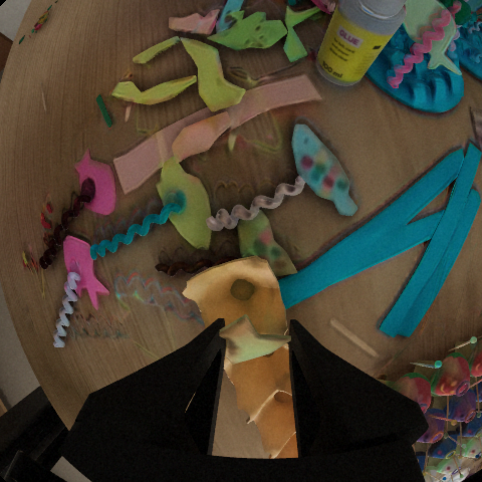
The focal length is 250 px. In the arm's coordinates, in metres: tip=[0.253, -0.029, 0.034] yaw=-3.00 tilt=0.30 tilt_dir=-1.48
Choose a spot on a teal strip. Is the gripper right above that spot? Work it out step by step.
Teal strip: pixel (405, 241)
Going straight down, the gripper lands at: (258, 301)
Offset right in the image ~ 0.113 m
Offset up in the image ~ 0.040 m
Image right, in the arm's axes = (cos(yaw), sin(yaw)) = (cos(-3.00), sin(-3.00)) = (-0.990, -0.141)
Image up, in the arm's axes = (-sin(yaw), cos(yaw)) = (0.141, -0.990)
Move = offset right * image right + offset up * image up = 0.113 * (-0.990, -0.141) + 0.040 * (0.141, -0.990) = (-0.106, -0.056) m
Target = tip + move = (0.253, -0.029) + (-0.106, -0.056) = (0.147, -0.085) m
Distance to move = sqrt((-0.106)**2 + (-0.056)**2) = 0.120 m
Lined up (within 0.02 m)? 0.120 >= 0.02, so no
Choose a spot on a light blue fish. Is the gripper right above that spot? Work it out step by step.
Light blue fish: pixel (307, 162)
Going straight down, the gripper lands at: (258, 301)
Offset right in the image ~ 0.032 m
Offset up in the image ~ 0.093 m
Image right, in the arm's axes = (cos(yaw), sin(yaw)) = (cos(-3.00), sin(-3.00)) = (-0.990, -0.141)
Image up, in the arm's axes = (-sin(yaw), cos(yaw)) = (0.141, -0.990)
Move = offset right * image right + offset up * image up = 0.032 * (-0.990, -0.141) + 0.093 * (0.141, -0.990) = (-0.019, -0.097) m
Target = tip + move = (0.253, -0.029) + (-0.019, -0.097) = (0.234, -0.126) m
Distance to move = sqrt((-0.019)**2 + (-0.097)**2) = 0.099 m
Lined up (within 0.02 m)? 0.099 >= 0.02, so no
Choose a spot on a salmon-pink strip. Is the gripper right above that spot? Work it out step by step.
Salmon-pink strip: pixel (288, 89)
Going straight down, the gripper lands at: (258, 301)
Offset right in the image ~ 0.021 m
Offset up in the image ~ 0.153 m
Image right, in the arm's axes = (cos(yaw), sin(yaw)) = (cos(-3.00), sin(-3.00)) = (-0.990, -0.141)
Image up, in the arm's axes = (-sin(yaw), cos(yaw)) = (0.141, -0.990)
Move = offset right * image right + offset up * image up = 0.021 * (-0.990, -0.141) + 0.153 * (0.141, -0.990) = (0.001, -0.154) m
Target = tip + move = (0.253, -0.029) + (0.001, -0.154) = (0.254, -0.183) m
Distance to move = sqrt(0.001**2 + (-0.154)**2) = 0.154 m
Lined up (within 0.02 m)? 0.154 >= 0.02, so no
